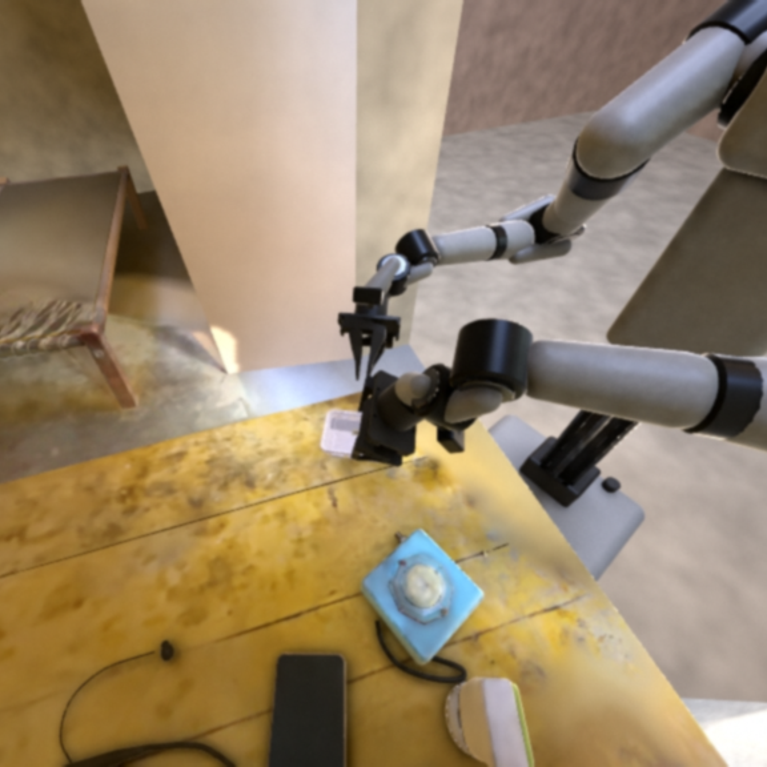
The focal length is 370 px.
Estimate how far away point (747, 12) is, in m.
0.373
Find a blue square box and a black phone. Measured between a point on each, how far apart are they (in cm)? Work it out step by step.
Blue square box: pixel (404, 582), depth: about 42.1 cm
Black phone: pixel (320, 731), depth: about 36.9 cm
Gap in the image plane: about 15.4 cm
Depth gap = 42.1 - 36.9 = 5.2 cm
Straight-line distance = sqrt(gap in the image plane^2 + depth gap^2) = sqrt(15.4^2 + 5.2^2) = 16.3 cm
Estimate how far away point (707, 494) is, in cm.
126.9
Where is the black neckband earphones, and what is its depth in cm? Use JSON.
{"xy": [127, 754], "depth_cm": 36.6}
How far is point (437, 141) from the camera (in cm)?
113.9
